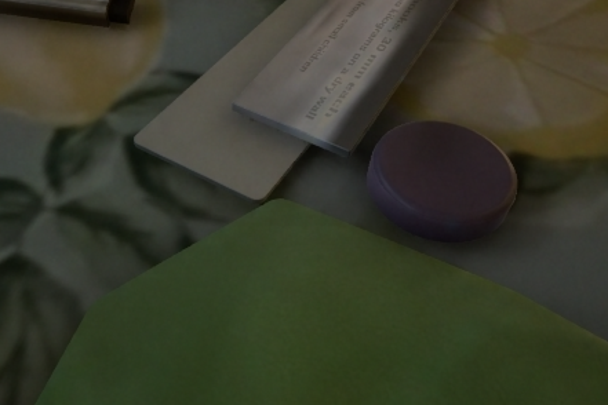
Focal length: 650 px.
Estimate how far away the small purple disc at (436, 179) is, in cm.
11.8
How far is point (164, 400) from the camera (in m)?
0.099
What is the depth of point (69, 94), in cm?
15.2
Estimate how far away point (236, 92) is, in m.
0.148
